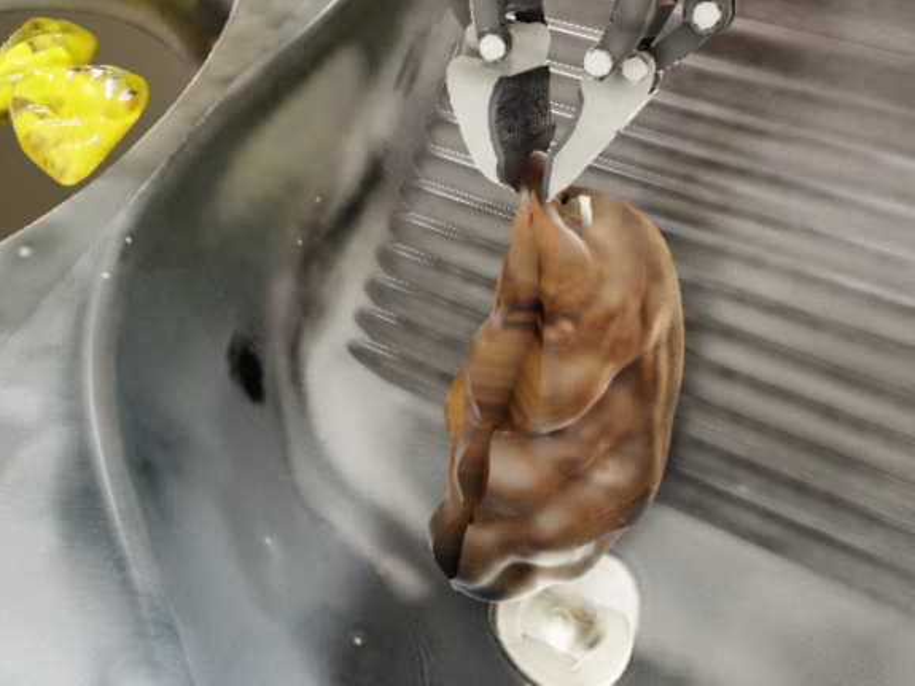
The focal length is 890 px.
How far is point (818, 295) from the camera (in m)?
0.393
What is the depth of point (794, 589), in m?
0.372
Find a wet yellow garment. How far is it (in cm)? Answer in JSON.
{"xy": [77, 115], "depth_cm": 60.9}
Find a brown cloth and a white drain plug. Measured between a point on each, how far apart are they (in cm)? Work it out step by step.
Brown cloth: at (570, 298), depth ≈ 30.5 cm
White drain plug: at (551, 624), depth ≈ 39.5 cm
Offset across the image ≈ 14.4 cm
Depth offset = 39.5 - 30.5 = 9.0 cm
Total distance = √(offset across the image² + depth offset²) = √(14.4² + 9.0²) = 17.0 cm
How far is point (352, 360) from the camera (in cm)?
45.0
